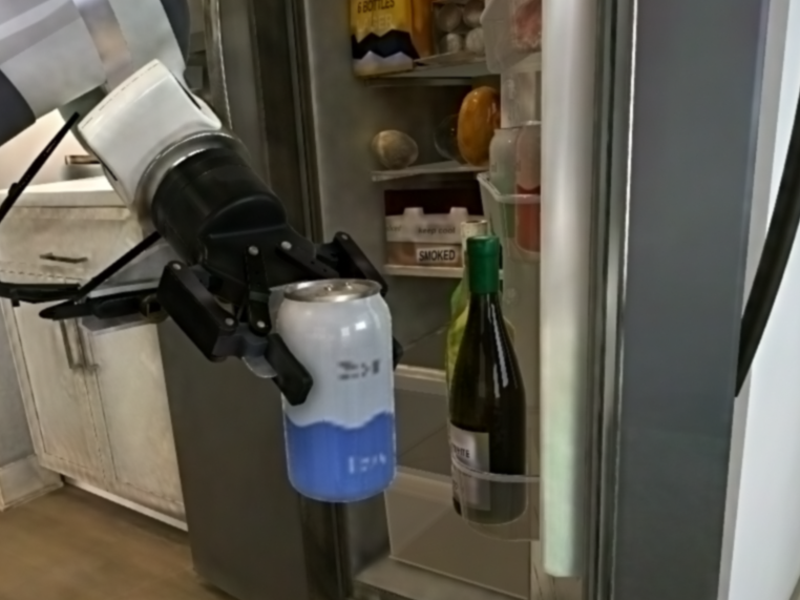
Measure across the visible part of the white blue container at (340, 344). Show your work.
True size ≈ 12.7 cm
Opposite edges: (331, 279), (341, 502)
Size in pixels = √((341 - 331)² + (502 - 279)²) = 223 px
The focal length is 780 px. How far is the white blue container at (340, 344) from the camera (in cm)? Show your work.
Depth = focal length · true size / size in pixels = 780 · 12.7 / 223 = 44.4 cm
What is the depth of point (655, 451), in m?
0.682
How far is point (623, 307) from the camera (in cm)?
64.5
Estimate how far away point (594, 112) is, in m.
0.624
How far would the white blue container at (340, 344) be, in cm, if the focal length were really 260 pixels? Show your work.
Depth = focal length · true size / size in pixels = 260 · 12.7 / 223 = 14.8 cm
